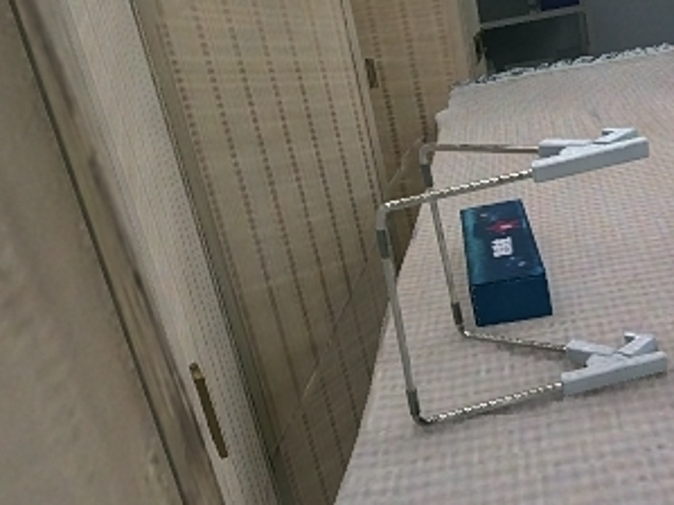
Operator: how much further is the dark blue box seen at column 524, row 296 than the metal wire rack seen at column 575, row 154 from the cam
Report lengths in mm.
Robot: ~153mm
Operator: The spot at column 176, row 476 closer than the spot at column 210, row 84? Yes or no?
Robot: yes
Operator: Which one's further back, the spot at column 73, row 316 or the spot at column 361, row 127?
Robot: the spot at column 361, row 127
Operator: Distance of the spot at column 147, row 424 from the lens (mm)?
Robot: ~387mm
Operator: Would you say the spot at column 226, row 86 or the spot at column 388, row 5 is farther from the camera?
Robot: the spot at column 388, row 5
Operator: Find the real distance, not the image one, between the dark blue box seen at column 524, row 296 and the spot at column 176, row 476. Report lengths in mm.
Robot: ~300mm
